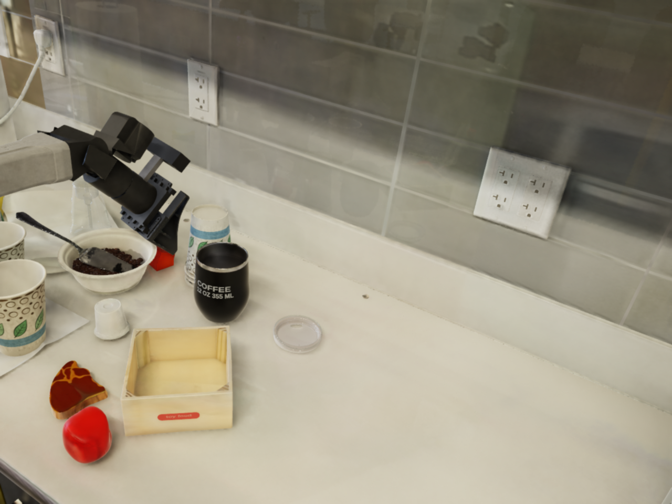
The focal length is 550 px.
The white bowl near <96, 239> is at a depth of 98.0 cm.
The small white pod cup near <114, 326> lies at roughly 82.4 cm from the camera.
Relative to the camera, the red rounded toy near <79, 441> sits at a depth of 62.9 cm.
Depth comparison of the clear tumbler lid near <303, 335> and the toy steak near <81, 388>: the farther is the clear tumbler lid.
